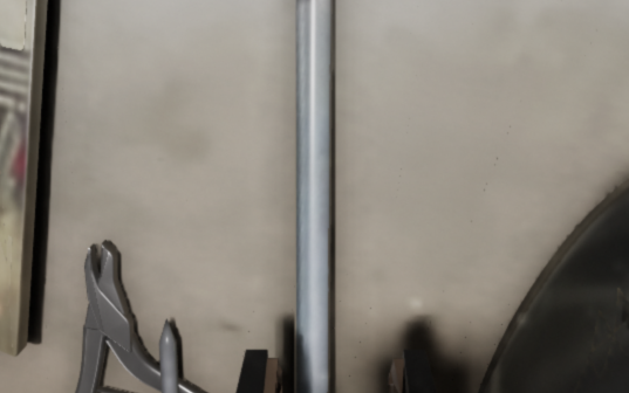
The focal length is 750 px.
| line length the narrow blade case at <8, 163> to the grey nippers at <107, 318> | 0.04 m |
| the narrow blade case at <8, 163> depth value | 0.16 m |
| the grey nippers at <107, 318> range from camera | 0.17 m |
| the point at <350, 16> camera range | 0.16 m |
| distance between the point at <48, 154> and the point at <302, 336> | 0.07 m |
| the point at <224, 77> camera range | 0.16 m |
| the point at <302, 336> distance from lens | 0.16 m |
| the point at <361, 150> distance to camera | 0.17 m |
